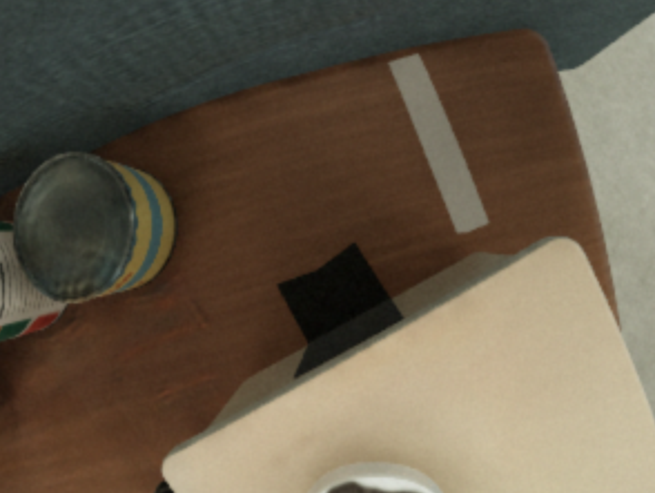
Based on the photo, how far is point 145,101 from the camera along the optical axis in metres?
0.214

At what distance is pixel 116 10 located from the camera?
0.437 feet

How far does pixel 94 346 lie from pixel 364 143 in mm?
180

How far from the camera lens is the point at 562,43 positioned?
0.893ft

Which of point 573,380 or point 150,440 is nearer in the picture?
point 573,380

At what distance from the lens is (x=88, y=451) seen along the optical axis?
0.805 ft

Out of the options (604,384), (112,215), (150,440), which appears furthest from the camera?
(150,440)

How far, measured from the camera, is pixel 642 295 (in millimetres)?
858

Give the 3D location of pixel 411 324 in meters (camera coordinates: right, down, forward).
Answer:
(0.023, 0.022, 0.134)

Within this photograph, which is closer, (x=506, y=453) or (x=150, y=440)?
(x=506, y=453)

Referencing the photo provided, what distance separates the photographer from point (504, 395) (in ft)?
0.433

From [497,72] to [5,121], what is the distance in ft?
0.764

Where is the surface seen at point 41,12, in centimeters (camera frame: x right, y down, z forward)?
(-8.4, -7.1, 11.6)

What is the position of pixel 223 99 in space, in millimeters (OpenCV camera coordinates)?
(-54, -77, 241)

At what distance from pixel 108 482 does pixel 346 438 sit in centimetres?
19.4

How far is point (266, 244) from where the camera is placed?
0.238 m

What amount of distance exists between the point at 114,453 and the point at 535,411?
22.9cm

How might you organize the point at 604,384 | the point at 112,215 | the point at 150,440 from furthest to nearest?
the point at 150,440 > the point at 112,215 > the point at 604,384

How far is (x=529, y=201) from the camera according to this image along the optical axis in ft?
0.759

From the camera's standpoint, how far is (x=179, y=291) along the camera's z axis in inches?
9.49

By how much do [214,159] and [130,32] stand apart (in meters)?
0.096

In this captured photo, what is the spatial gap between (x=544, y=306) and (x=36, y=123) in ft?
0.703

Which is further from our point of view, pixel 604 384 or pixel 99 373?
pixel 99 373
